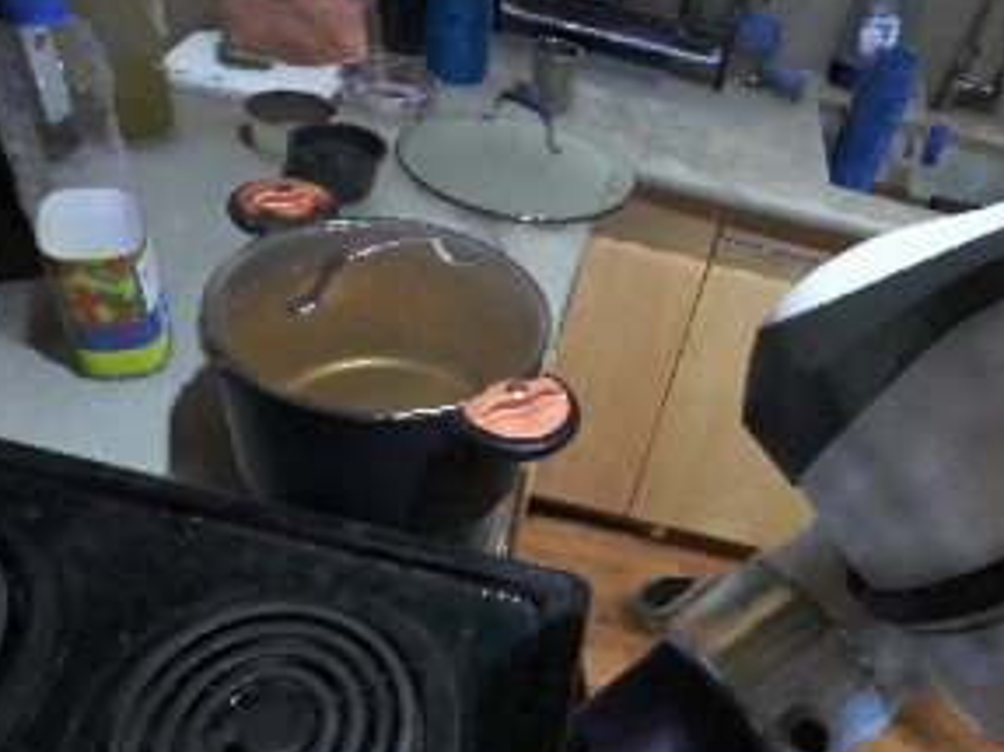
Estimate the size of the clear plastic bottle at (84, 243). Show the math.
Actual span ≈ 24.1 cm
Edge pixels: (33, 24), (116, 377)
Span in pixels = √((116 - 33)² + (377 - 24)²) = 363 px
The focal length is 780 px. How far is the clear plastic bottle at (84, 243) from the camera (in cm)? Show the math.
Depth = focal length · actual span / span in pixels = 780 · 24.1 / 363 = 51.8 cm
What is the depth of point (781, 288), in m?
1.23
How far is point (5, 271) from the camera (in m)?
0.67
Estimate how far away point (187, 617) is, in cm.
44.3
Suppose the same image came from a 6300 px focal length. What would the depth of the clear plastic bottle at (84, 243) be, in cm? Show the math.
Depth = focal length · actual span / span in pixels = 6300 · 24.1 / 363 = 418.3 cm
